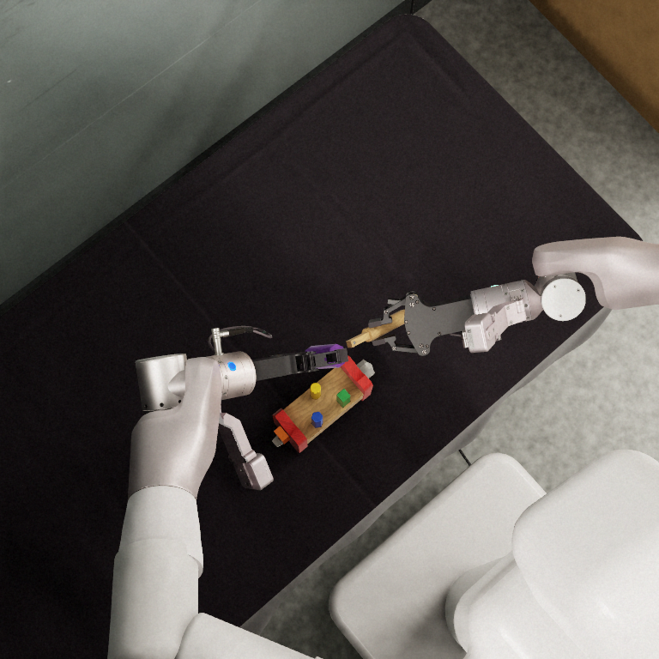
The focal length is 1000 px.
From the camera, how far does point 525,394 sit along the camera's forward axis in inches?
90.11

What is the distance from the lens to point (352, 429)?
4.970 ft

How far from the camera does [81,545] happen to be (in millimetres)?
1464

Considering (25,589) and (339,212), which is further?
(339,212)

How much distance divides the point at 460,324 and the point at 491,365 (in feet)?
0.584

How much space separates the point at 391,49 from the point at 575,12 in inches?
36.73

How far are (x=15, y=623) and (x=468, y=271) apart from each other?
0.856 m

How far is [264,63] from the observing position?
2.203 m

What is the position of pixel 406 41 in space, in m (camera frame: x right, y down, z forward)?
(0.129, -0.485, 1.687)

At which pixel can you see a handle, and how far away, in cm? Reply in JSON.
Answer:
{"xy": [362, 337], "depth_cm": 139.7}

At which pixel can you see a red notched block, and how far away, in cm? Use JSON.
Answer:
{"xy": [278, 416], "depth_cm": 143.3}

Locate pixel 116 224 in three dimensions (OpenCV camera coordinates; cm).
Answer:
(-49.0, -24.2, 230.1)

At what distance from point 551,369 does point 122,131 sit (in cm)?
108.8

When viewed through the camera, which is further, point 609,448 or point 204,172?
point 609,448

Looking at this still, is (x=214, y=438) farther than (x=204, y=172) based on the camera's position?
No

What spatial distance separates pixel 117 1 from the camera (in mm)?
1642

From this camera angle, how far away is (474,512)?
6.409 feet

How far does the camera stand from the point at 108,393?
4.997 ft

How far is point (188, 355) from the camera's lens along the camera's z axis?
154.0 centimetres
